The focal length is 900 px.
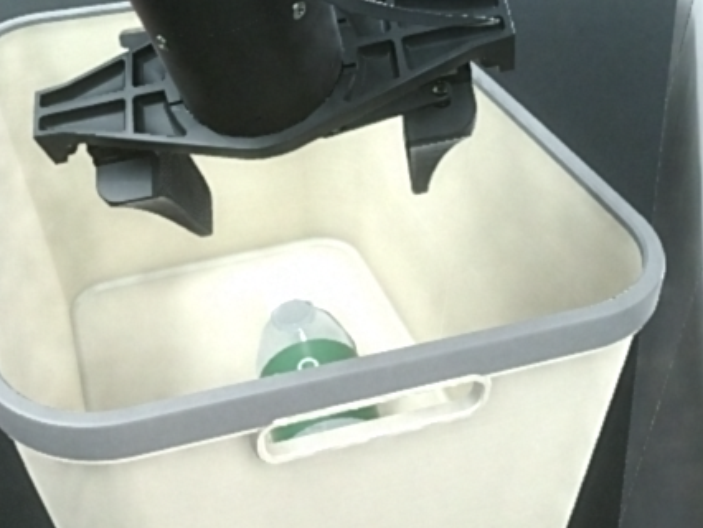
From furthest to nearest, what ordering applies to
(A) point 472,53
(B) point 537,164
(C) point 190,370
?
1. (C) point 190,370
2. (B) point 537,164
3. (A) point 472,53

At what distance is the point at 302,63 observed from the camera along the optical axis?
26.6 cm

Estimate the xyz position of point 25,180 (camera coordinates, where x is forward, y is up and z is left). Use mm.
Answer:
(537, 52, 202)

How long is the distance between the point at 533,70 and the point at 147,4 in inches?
28.47

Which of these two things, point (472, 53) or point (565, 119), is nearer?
point (472, 53)

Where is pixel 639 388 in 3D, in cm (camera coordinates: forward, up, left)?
(112.1, -14.8, -34.0)

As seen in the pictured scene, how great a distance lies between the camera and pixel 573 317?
309 millimetres

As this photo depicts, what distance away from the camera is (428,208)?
1.757ft

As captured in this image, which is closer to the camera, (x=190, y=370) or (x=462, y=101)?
(x=462, y=101)

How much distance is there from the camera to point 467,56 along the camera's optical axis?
29.2 cm

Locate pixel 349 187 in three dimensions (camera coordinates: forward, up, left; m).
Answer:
(0.646, 0.055, 0.002)

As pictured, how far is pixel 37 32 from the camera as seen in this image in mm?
520

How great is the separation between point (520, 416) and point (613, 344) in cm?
4.3

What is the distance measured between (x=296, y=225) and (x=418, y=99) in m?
0.372

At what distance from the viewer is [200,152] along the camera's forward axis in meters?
0.293

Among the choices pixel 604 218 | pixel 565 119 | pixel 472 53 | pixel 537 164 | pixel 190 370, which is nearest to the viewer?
pixel 472 53

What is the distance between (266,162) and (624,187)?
11.87 inches

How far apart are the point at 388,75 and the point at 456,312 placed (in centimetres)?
25.2

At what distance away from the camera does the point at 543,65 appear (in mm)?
915

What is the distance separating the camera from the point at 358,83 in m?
0.293

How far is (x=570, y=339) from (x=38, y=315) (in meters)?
0.263

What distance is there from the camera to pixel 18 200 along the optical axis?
48.1 cm
